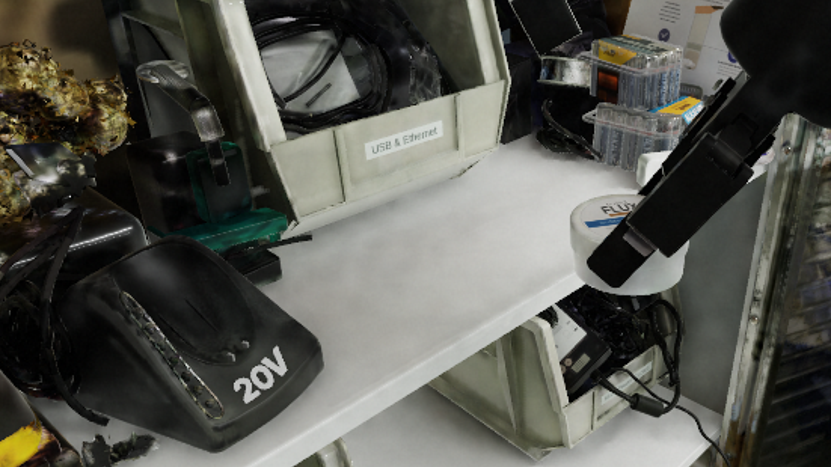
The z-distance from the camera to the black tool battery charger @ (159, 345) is 37.8 cm.
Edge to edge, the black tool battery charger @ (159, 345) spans 10.7 cm.
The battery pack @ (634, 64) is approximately 8.9 cm in width.
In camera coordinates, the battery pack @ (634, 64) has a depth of 65.7 cm.
